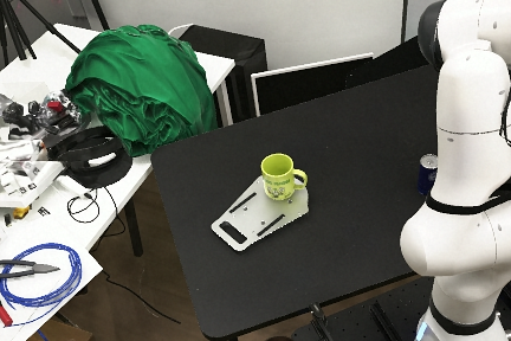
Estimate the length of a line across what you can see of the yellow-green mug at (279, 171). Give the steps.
Real size ≈ 12.1 cm
Opposite edges: (271, 155), (291, 195)
Size in the image = √((291 - 271)² + (195 - 155)²) = 45 px
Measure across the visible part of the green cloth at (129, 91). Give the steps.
Real size ≈ 42.5 cm
Opposite edges: (81, 109), (201, 65)
Size in the image = √((201 - 81)² + (109 - 65)²) = 128 px
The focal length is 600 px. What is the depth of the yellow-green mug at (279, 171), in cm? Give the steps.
Distance = focal length · real size / size in the image = 600 · 12.1 / 45 = 161.3 cm
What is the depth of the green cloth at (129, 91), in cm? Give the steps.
Distance = focal length · real size / size in the image = 600 · 42.5 / 128 = 199.2 cm
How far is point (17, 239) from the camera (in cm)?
172.2
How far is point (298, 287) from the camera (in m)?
1.463
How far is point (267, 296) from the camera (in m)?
1.457
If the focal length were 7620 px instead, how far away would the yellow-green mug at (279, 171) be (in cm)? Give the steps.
Distance = focal length · real size / size in the image = 7620 · 12.1 / 45 = 2048.9 cm
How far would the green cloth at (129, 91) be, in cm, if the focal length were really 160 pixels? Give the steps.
Distance = focal length · real size / size in the image = 160 · 42.5 / 128 = 53.1 cm
